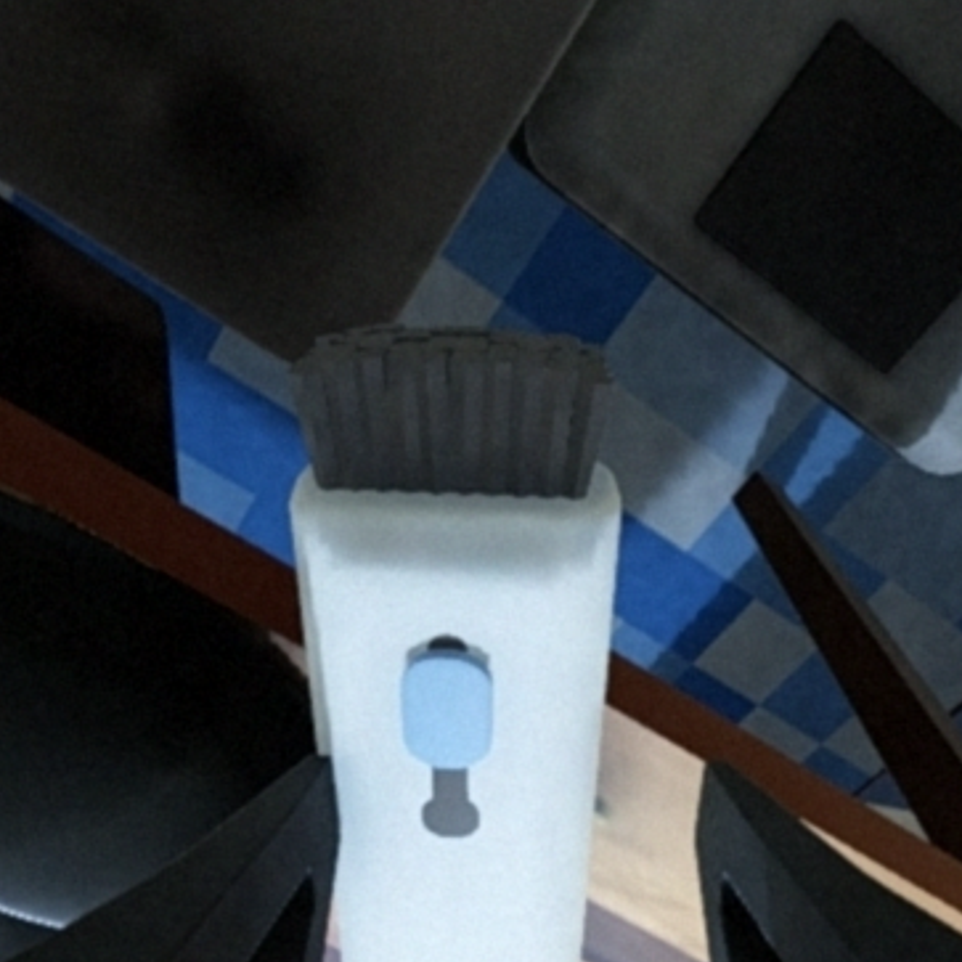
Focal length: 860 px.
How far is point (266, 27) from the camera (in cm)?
25.0
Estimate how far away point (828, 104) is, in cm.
58.2
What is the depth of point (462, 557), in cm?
9.3
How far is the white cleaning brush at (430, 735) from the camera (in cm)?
11.1
